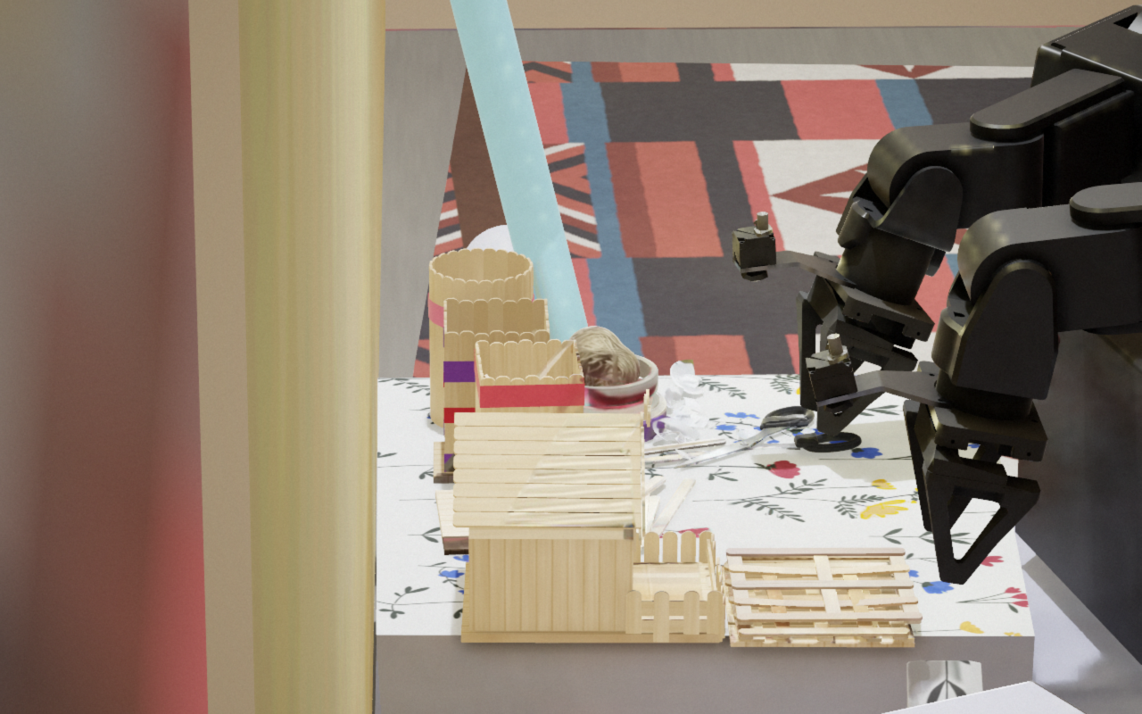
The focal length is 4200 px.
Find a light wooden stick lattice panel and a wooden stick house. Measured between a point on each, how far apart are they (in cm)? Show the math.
Light wooden stick lattice panel: pixel (827, 573), depth ~ 263.8 cm
Wooden stick house: pixel (517, 483), depth ~ 255.4 cm
Offset across the image ~ 20.2 cm
Depth offset = 263.8 - 255.4 = 8.4 cm
Distance = sqrt(offset across the image**2 + depth offset**2) = sqrt(20.2**2 + 8.4**2) = 21.9 cm
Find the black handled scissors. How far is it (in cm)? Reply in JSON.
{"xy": [770, 424], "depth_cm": 290.9}
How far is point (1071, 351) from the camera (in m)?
3.012
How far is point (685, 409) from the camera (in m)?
2.940
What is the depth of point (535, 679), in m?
2.595
